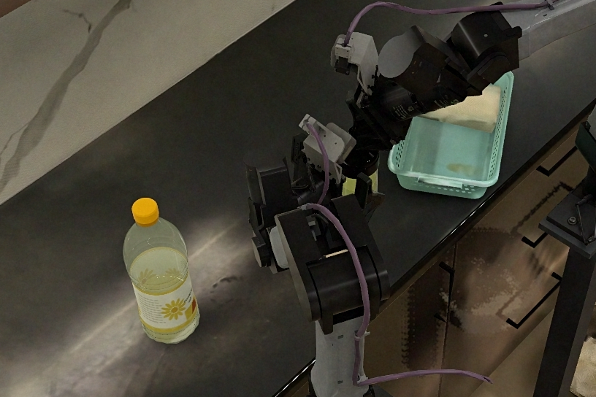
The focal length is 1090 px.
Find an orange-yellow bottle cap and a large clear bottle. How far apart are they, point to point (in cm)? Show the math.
Orange-yellow bottle cap: at (144, 215), depth ≈ 139.7 cm
Large clear bottle: at (152, 265), depth ≈ 144.0 cm
Difference across the image ≈ 6.4 cm
Depth difference = 144.0 − 139.7 = 4.3 cm
Distance = √(difference across the image² + depth difference²) = √(6.4² + 4.3²) = 7.7 cm
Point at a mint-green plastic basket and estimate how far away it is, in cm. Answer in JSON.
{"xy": [449, 154], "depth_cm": 182.4}
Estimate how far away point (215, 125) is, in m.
1.872
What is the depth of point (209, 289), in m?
1.654
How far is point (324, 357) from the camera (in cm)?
127.5
